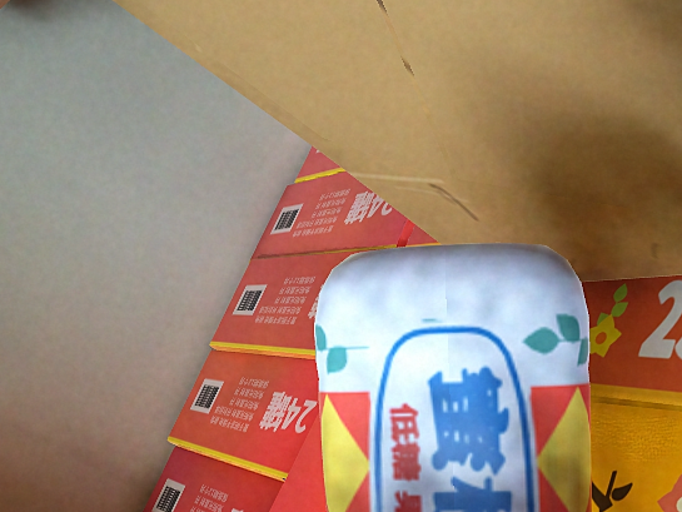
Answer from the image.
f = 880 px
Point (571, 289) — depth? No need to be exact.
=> Around 17 centimeters.
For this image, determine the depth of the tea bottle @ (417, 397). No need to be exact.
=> 17 centimeters or so.
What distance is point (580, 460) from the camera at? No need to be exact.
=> Depth: 17 centimeters.
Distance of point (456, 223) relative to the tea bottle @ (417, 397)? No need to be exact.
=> approx 31 centimeters
